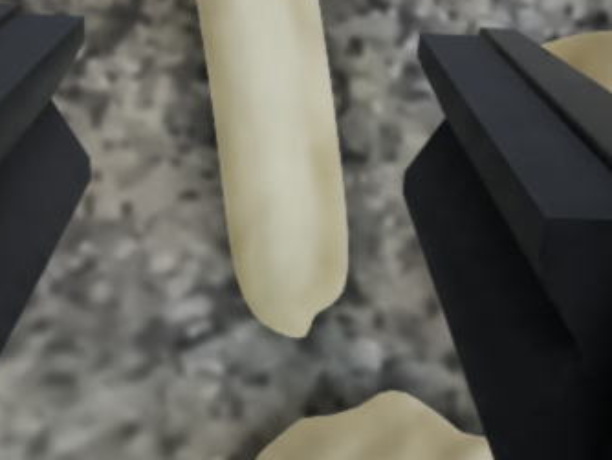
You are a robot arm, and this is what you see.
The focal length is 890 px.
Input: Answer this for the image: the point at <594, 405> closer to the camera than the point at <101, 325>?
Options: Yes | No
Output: Yes
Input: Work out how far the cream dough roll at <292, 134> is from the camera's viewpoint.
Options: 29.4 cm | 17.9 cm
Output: 17.9 cm
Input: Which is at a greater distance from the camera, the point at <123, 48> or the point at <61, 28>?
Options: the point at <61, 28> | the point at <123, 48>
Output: the point at <123, 48>
